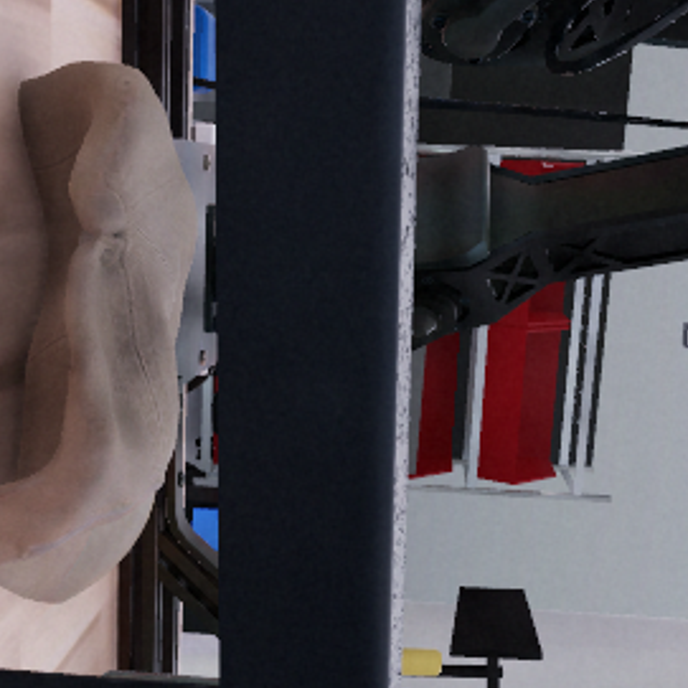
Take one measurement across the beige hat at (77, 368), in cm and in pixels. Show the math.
Physical span ≈ 20.1 cm
Opposite edges: (34, 601), (134, 69)
Span in the image = sqrt((134 - 34)^2 + (601 - 69)^2) = 541 px
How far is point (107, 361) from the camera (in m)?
0.390
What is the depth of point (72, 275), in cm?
38.3
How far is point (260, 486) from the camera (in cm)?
8.3
